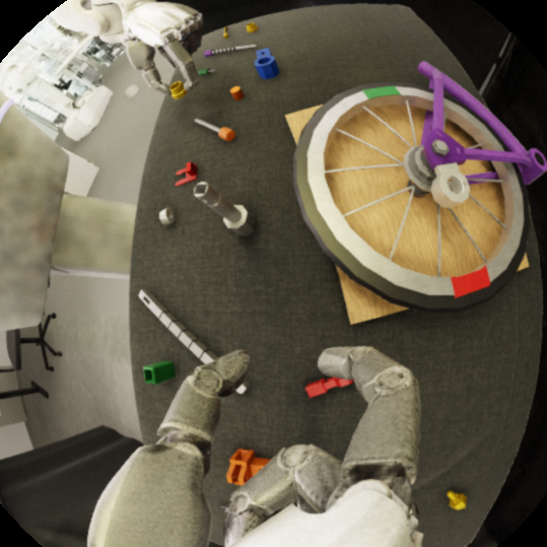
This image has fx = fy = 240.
The distance from the camera to the handle located at <164, 370> is 27.0 centimeters.
The handle located at <164, 370> and the bar located at <188, 336> sit about 5.9 centimeters from each other.
In this image, the depth of the bar located at <188, 336> is roughly 27.7 centimeters.
The depth of the lever located at <321, 388> is 22.6 centimeters.
